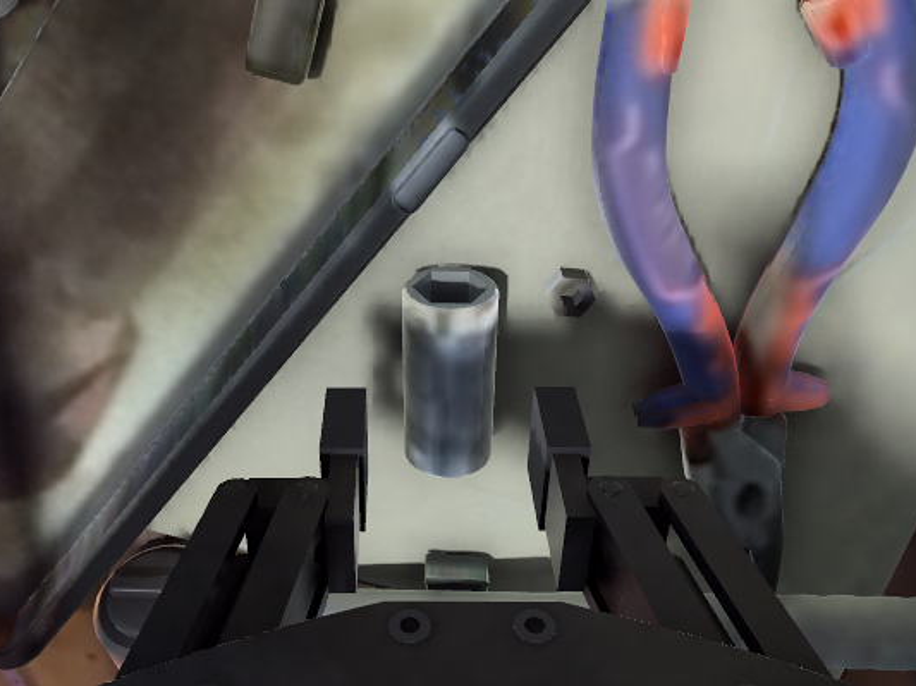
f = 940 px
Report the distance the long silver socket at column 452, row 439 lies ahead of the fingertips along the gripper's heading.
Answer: 0.034 metres
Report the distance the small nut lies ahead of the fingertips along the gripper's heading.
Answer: 0.051 metres
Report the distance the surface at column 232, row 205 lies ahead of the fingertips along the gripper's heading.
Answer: 0.037 metres
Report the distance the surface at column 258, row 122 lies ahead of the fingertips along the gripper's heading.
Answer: 0.037 metres
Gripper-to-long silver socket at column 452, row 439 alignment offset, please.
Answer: Right by 0.003 metres, then down by 0.029 metres
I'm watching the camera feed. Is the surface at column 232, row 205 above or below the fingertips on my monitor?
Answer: Above
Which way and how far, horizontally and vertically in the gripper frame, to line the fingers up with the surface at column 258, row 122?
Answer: Left by 0.035 metres, then up by 0.043 metres
